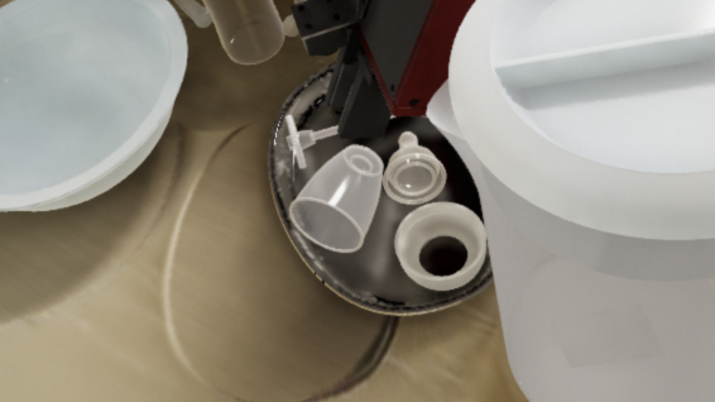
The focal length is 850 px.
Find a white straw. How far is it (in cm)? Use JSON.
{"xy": [308, 137], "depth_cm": 54.0}
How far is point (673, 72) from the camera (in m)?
0.275
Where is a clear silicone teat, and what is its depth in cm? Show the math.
Pixel: (416, 187)
Edge pixels: (389, 195), (431, 152)
Apparent size = sqrt((431 - 389)**2 + (195 - 152)**2) = 60 px
Actual size ~ 3.6 cm
Depth = focal length * actual size / apparent size = 850 * 3.6 / 60 = 51.0 cm
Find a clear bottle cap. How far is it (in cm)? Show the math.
Pixel: (344, 205)
Edge pixels: (316, 243), (365, 146)
Apparent size = sqrt((365 - 316)**2 + (243 - 146)**2) = 109 px
Actual size ~ 6.6 cm
Depth = focal length * actual size / apparent size = 850 * 6.6 / 109 = 51.5 cm
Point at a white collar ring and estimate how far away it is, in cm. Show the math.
Pixel: (416, 229)
Edge pixels: (395, 246), (486, 246)
Apparent size = 486 - 395 = 91 px
Actual size ~ 5.0 cm
Depth = focal length * actual size / apparent size = 850 * 5.0 / 91 = 46.7 cm
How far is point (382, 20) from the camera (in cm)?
43.8
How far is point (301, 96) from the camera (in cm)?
57.2
